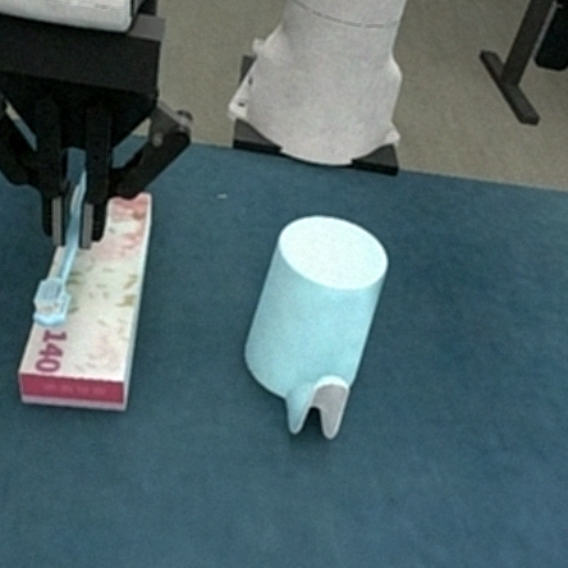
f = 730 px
distance from camera to point 33,160 = 42 cm
distance the light blue cup at pixel 325,311 to the light blue toothbrush at pixel 53,298 = 16 cm
lens-to-light blue toothbrush at pixel 53,298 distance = 40 cm
point 271,294 or point 431,289 farther away = point 431,289
measured depth of the light blue cup at pixel 325,311 = 44 cm
straight-line distance point 431,289 to point 33,160 = 34 cm
3D distance between point 452,534 and point 435,367 = 13 cm
point 513,260 depth from viewpoint = 67 cm
